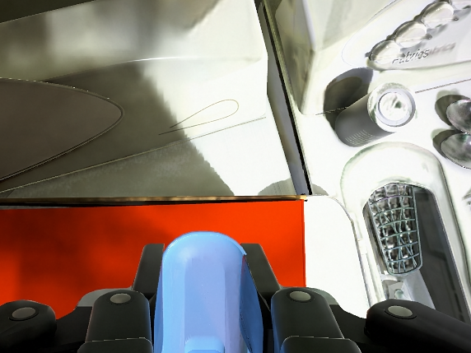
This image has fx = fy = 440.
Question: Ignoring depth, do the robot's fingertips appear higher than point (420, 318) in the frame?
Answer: yes

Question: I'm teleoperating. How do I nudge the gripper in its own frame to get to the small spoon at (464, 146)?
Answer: right: 281 mm / up: 4 mm / forward: 320 mm

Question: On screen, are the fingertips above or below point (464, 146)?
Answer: below

